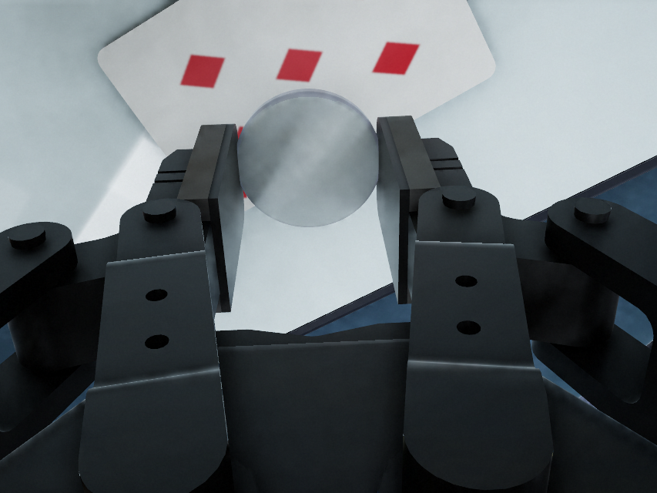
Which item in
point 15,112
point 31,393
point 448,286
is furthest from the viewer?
point 15,112

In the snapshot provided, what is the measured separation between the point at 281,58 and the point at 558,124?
78 mm

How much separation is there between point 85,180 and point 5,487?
15.2 cm

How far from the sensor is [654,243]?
0.10 meters

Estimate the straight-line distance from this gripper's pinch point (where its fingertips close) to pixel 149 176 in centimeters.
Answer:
7.5

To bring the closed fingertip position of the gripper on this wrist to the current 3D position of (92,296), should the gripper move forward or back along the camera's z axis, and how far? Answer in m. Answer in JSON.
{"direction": "back", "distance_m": 0.044}

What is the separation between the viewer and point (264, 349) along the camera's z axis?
87 mm

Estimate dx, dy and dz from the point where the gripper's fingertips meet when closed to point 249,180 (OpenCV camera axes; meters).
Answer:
(-0.012, 0.000, 0.002)

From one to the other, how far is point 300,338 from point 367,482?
24 millimetres

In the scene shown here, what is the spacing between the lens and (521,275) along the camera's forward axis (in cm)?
11.2

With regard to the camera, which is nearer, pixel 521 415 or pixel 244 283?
pixel 521 415

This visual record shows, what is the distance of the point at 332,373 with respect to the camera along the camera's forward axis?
0.08 metres

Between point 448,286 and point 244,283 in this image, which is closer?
point 448,286

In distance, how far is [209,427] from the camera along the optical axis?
6.4 centimetres

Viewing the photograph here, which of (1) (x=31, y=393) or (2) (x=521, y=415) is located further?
(1) (x=31, y=393)

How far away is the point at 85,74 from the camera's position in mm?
197

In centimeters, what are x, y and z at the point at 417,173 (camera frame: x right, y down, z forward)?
(1.5, -1.2, 12.7)

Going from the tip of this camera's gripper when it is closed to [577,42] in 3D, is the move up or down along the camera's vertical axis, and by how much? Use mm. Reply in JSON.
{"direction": "up", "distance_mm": 39}

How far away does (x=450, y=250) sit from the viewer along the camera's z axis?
0.306ft

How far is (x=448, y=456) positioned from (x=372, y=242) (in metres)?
0.17

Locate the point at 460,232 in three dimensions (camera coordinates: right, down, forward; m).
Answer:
(0.018, -0.002, 0.107)

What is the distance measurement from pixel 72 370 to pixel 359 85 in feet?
0.37

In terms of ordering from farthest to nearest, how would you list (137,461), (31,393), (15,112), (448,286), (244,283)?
(244,283), (15,112), (31,393), (448,286), (137,461)

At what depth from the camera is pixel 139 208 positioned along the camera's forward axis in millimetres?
117

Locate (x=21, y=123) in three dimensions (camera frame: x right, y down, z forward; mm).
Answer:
(-82, -33, 203)

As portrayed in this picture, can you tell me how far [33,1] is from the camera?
18.7 centimetres

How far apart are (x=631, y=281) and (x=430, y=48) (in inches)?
4.40
